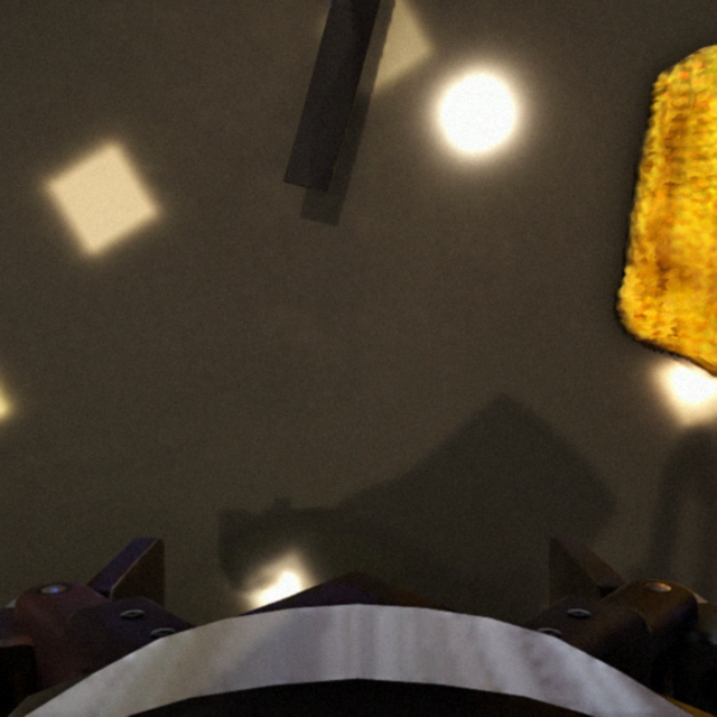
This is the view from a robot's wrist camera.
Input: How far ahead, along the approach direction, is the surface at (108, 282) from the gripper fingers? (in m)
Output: 0.235 metres.
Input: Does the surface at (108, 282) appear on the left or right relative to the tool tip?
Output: Left.
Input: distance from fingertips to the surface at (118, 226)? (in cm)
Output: 28.7 centimetres.
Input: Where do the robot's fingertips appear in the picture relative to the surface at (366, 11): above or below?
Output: Below.
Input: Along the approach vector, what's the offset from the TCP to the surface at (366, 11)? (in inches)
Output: 6.0 inches.
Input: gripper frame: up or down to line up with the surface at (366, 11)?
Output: Up.
